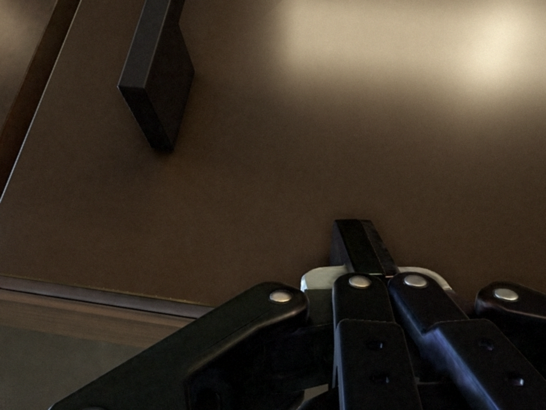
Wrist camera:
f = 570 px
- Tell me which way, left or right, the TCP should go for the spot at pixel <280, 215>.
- Left
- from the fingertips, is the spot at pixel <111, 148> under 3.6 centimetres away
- No
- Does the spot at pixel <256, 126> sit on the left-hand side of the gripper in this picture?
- Yes
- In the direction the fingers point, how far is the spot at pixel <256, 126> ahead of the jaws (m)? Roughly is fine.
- 0.04 metres
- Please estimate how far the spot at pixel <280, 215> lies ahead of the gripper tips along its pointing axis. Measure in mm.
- 13 millimetres
